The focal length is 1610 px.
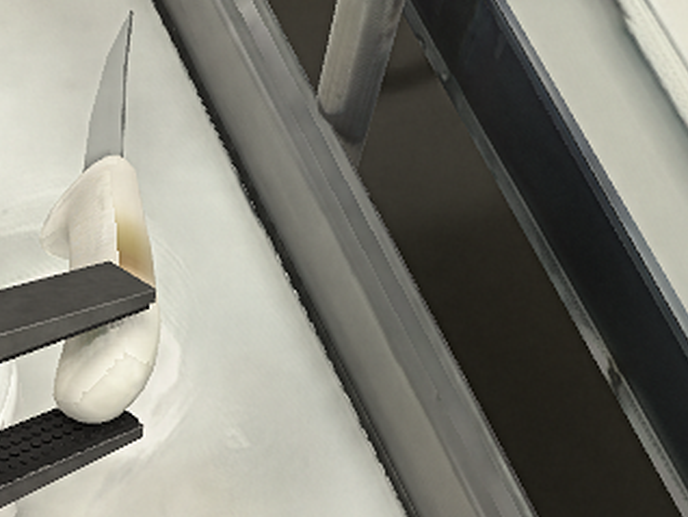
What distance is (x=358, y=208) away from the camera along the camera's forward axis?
0.765 m

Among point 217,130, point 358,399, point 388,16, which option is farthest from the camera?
point 217,130

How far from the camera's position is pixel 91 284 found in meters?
0.466

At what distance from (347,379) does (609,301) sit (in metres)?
0.141

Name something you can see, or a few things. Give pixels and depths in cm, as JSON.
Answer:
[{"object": "knife", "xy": [70, 232], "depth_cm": 54.4}]

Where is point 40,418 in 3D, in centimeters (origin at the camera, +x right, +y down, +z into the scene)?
(-9.2, 4.8, 48.2)

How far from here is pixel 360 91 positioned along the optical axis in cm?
74.5

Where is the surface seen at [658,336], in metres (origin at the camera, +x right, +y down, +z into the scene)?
(0.154, 0.038, 0.803)

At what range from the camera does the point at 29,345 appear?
439mm

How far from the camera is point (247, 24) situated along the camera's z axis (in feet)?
2.656

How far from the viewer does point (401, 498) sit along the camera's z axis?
817 mm

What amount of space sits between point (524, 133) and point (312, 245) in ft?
0.452

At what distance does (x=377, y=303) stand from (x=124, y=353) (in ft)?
1.000

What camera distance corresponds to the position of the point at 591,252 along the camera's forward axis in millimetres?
839

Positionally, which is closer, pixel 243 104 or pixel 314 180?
pixel 314 180

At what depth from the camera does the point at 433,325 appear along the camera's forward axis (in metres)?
0.736

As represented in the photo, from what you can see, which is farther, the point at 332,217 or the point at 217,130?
the point at 217,130

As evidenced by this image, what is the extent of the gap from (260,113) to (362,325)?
0.122 m
